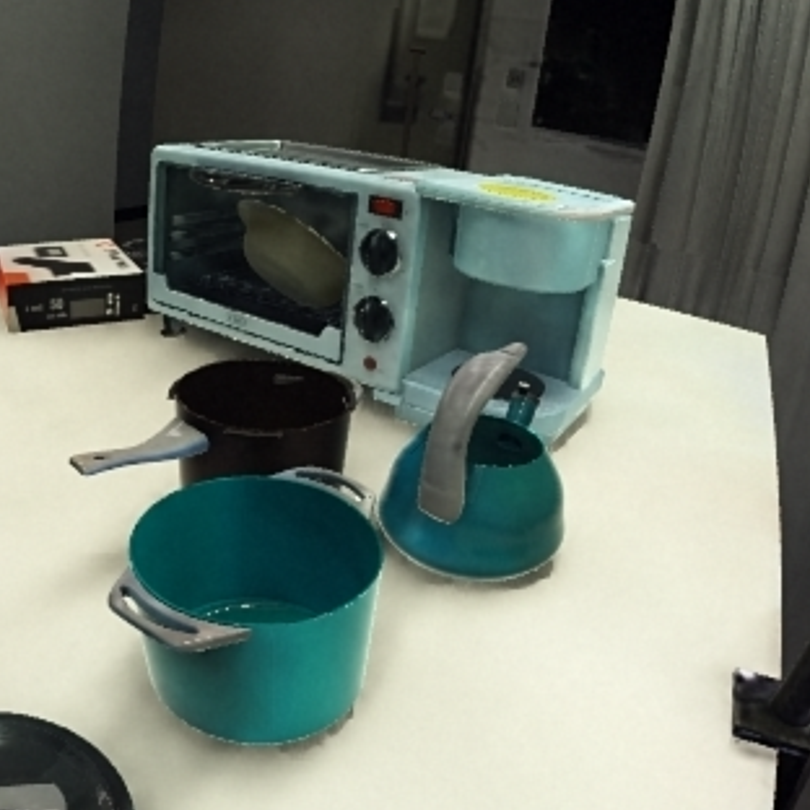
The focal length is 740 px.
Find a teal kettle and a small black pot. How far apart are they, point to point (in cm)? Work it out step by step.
Teal kettle: at (440, 489), depth ≈ 40.7 cm
Small black pot: at (247, 403), depth ≈ 50.3 cm
Difference across the image ≈ 14.1 cm
Depth difference = 50.3 - 40.7 = 9.6 cm
Distance = √(difference across the image² + depth difference²) = √(14.1² + 9.6²) = 17.1 cm
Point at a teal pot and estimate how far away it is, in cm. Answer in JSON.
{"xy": [242, 603], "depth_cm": 38.0}
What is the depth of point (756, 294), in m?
1.605
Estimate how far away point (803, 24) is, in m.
1.404
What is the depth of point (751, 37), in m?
1.585
